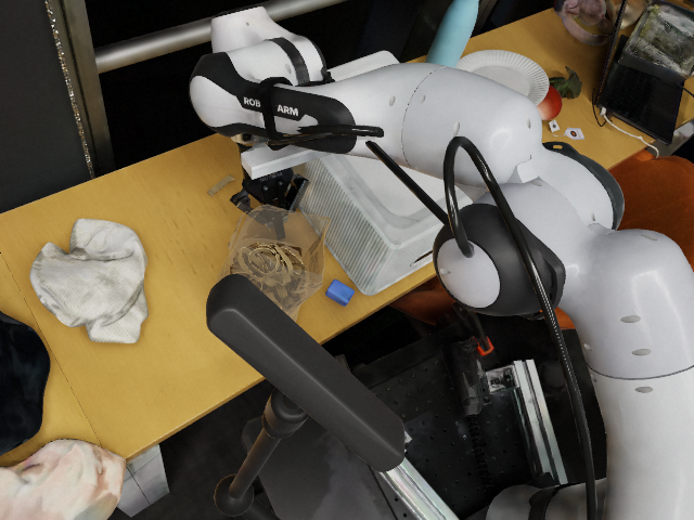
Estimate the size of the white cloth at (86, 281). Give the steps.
Actual size: about 16.7 cm
Edges: (30, 281), (144, 281)
Apparent size = 144 - 30 = 114 px
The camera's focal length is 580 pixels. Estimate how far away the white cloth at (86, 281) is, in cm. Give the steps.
Depth = focal length * actual size / apparent size = 580 * 16.7 / 114 = 85.0 cm
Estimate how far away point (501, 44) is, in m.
1.451
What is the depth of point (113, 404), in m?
0.864
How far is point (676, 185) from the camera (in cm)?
134.5
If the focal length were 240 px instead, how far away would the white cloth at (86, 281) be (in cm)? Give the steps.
Depth = focal length * actual size / apparent size = 240 * 16.7 / 114 = 35.2 cm
